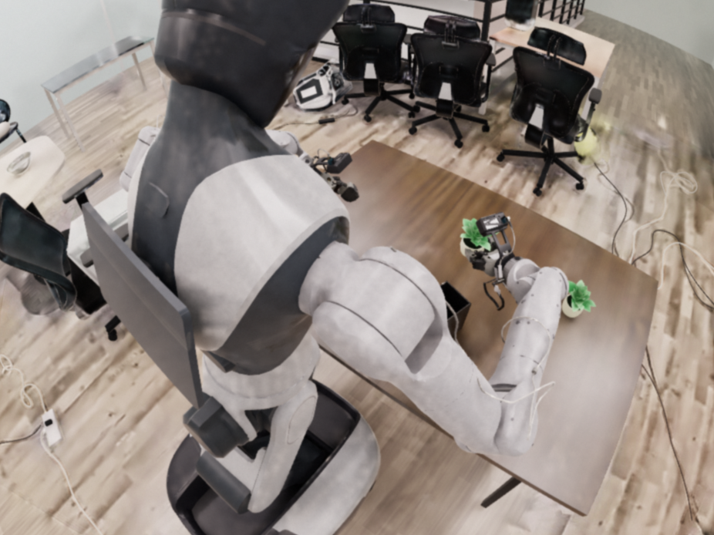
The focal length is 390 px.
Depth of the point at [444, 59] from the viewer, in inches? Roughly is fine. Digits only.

88

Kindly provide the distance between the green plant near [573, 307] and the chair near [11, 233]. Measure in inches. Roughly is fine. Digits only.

81

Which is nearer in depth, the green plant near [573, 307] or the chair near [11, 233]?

green plant

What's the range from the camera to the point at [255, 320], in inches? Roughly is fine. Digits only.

17

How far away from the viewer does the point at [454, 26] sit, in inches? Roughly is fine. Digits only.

76

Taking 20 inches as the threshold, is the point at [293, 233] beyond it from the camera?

Nope.

